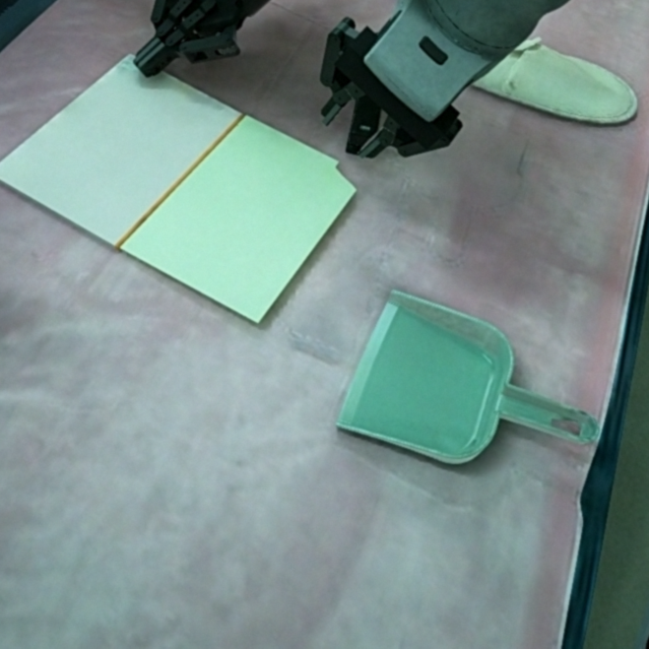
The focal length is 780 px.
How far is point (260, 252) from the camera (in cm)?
73.5
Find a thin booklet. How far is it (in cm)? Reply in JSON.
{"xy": [192, 216], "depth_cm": 74.9}
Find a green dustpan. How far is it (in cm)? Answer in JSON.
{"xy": [457, 370], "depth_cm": 71.0}
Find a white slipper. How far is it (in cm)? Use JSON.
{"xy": [544, 90], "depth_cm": 93.7}
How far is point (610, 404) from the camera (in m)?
0.722
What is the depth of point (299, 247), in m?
0.744
